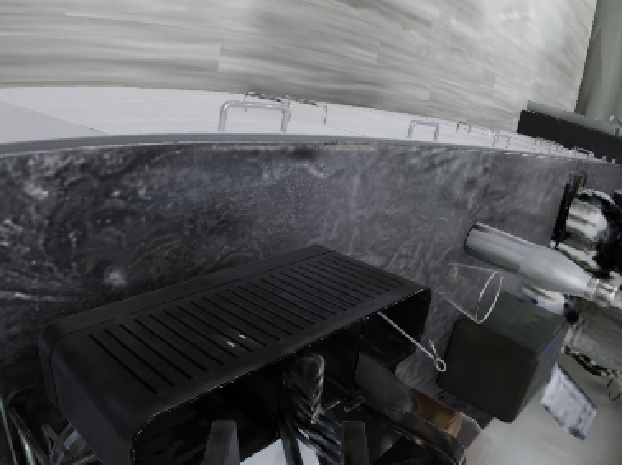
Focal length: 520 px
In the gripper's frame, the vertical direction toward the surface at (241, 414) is down.
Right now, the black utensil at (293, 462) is 4 inches from the gripper tips.
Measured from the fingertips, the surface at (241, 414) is 6 inches away.
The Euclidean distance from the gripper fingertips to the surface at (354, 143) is 16 inches.
